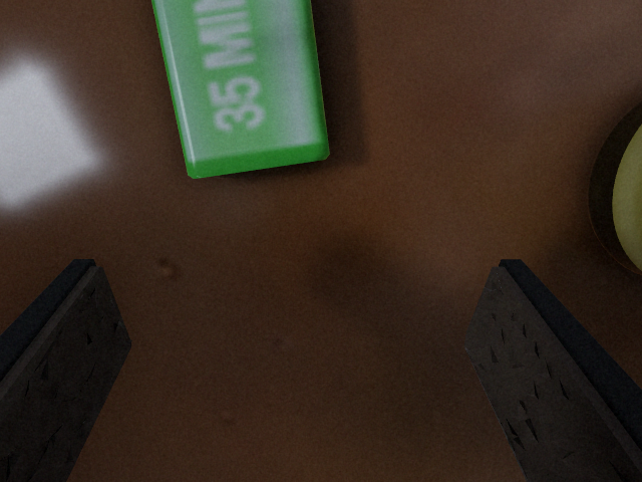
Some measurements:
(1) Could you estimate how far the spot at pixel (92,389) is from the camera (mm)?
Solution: Approximately 69 mm.
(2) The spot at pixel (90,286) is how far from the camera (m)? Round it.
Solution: Approximately 0.07 m.
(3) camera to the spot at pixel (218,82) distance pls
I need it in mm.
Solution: Approximately 110 mm.
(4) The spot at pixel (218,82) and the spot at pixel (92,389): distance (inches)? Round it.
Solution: Approximately 3 in.
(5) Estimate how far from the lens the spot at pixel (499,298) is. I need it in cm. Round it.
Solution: Approximately 7 cm.
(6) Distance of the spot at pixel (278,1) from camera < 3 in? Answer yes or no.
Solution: No.
